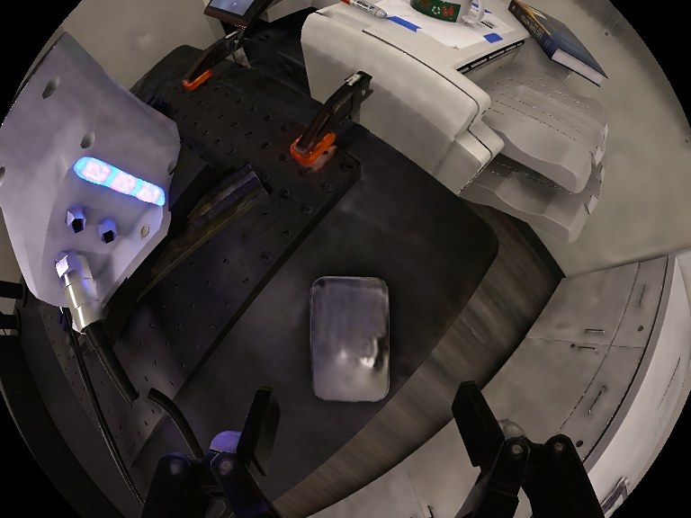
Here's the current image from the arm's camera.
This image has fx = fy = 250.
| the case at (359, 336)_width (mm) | 58 |
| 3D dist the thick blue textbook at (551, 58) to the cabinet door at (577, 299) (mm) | 1106 |
